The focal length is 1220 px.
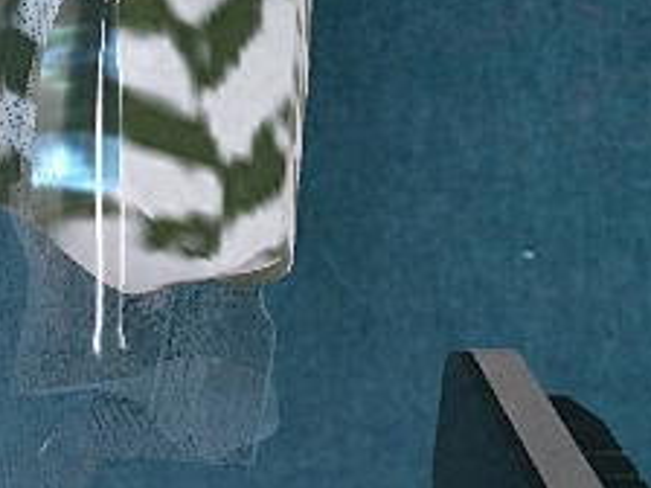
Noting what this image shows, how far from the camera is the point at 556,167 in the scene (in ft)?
1.549

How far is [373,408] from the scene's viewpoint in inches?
18.17

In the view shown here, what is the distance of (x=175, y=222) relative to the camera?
0.214m

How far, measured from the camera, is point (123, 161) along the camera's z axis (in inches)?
8.08

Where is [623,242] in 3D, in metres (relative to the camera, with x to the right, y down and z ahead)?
(0.106, -0.001, 0.469)

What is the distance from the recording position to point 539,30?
0.478 m

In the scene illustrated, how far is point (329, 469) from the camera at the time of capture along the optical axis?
1.505 ft

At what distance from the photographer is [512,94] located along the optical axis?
0.475m

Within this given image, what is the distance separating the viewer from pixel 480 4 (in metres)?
0.479

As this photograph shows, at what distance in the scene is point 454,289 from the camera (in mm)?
467
